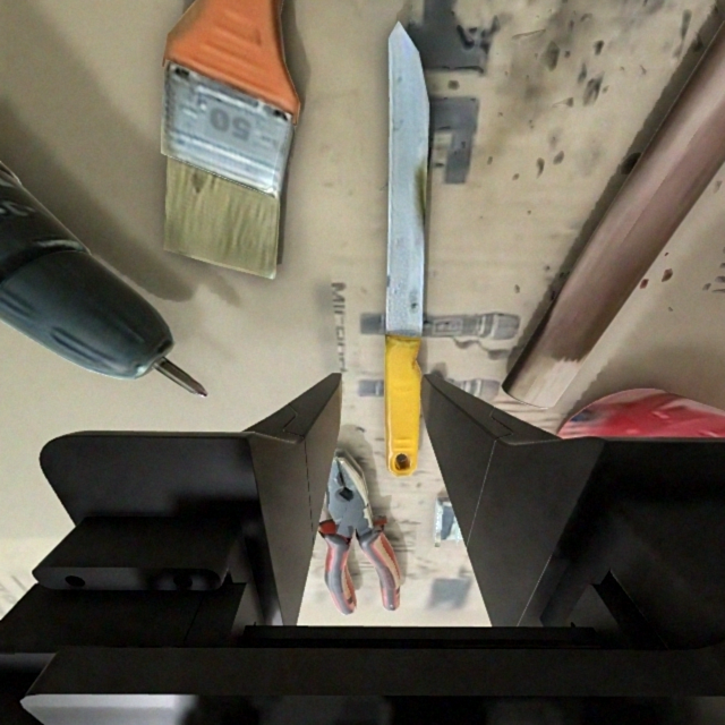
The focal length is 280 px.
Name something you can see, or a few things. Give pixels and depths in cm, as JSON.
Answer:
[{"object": "orange handled paintbrush", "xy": [209, 47], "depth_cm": 10.6}, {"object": "yellow handled knife", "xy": [412, 111], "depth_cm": 11.9}]

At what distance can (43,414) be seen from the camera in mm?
198

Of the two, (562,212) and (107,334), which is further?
(562,212)

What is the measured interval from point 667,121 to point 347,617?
47.4 centimetres

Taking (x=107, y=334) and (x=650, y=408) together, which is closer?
(x=107, y=334)

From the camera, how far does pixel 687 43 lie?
0.375ft

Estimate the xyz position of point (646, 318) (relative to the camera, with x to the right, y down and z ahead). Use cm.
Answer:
(16.9, -2.6, 16.6)

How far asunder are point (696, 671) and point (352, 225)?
159mm

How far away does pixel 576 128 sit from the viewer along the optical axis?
127 millimetres

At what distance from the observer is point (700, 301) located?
16.1 centimetres

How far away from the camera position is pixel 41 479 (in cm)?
22.7

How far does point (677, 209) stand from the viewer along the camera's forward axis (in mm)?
119

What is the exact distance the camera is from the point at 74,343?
0.379 feet

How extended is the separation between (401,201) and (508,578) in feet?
0.47

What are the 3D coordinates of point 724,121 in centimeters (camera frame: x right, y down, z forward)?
(13.8, -9.2, 10.6)

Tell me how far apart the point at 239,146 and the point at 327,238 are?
0.05 m

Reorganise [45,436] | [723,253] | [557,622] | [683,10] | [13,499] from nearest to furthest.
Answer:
[557,622] → [683,10] → [723,253] → [45,436] → [13,499]

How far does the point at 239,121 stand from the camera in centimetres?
11.5
